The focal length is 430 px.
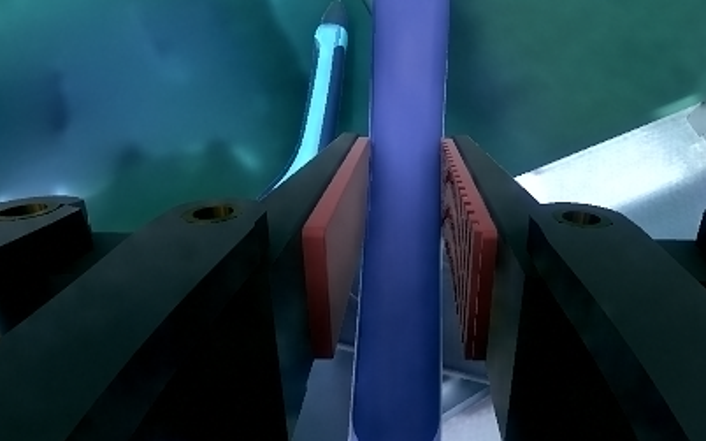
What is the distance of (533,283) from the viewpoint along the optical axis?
41mm

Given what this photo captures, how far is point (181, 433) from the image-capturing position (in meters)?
0.053

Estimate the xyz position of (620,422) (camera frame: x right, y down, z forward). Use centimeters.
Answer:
(3.1, 2.3, 4.5)

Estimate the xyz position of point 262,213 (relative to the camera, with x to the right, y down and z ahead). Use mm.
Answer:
(-9, -1, 48)

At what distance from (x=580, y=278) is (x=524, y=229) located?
0.075ft

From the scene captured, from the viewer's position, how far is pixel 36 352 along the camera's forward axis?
27 mm

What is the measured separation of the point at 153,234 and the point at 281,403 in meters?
0.023

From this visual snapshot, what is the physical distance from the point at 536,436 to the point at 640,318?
0.094 ft

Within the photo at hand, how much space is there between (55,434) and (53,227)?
0.104 ft

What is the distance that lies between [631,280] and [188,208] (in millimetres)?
44

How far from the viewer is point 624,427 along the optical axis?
0.148 ft

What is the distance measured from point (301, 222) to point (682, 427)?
0.047 metres

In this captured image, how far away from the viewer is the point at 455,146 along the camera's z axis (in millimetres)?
107

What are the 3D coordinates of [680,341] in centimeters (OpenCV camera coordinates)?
(2.0, 0.7, 2.3)

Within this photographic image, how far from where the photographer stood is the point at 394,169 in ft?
0.379

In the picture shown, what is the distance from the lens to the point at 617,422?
0.045 meters

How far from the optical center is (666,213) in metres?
0.213

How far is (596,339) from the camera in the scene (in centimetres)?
2.8
